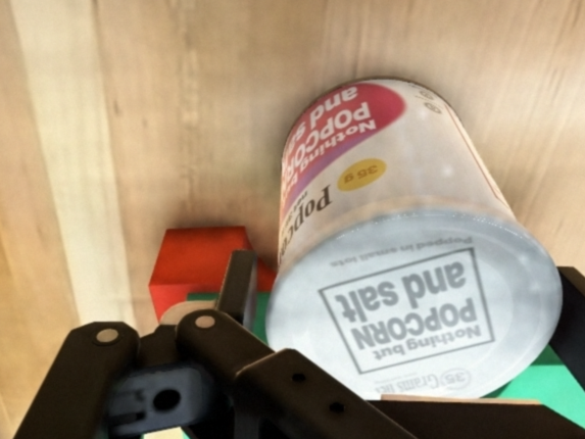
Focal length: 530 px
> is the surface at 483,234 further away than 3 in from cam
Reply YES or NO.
YES
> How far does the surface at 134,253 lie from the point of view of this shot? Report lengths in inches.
9.5 in
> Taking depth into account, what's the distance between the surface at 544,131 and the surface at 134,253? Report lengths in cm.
18.1 cm
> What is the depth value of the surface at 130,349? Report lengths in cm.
10.2 cm
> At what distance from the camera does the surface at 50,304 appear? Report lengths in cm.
26.0 cm
